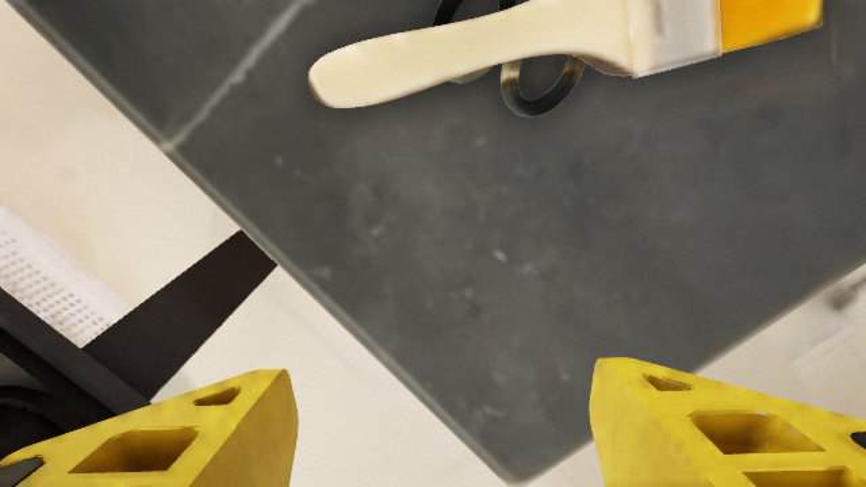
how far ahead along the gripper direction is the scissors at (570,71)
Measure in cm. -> roughly 12.7 centimetres
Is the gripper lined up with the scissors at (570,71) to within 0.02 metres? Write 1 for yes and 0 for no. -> 0
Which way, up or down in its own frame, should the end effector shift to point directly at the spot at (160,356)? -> down
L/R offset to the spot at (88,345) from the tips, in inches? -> 6.9 inches to the left
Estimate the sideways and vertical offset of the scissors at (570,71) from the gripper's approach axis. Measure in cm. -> 4.6 centimetres to the right and 2.0 centimetres up
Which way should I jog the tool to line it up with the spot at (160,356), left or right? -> left
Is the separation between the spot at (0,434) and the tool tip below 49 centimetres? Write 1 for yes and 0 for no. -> 1
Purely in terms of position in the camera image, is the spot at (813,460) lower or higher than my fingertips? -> lower
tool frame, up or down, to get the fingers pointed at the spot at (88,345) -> down
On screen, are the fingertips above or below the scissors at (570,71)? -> below
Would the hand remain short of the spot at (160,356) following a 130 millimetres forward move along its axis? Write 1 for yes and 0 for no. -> 1
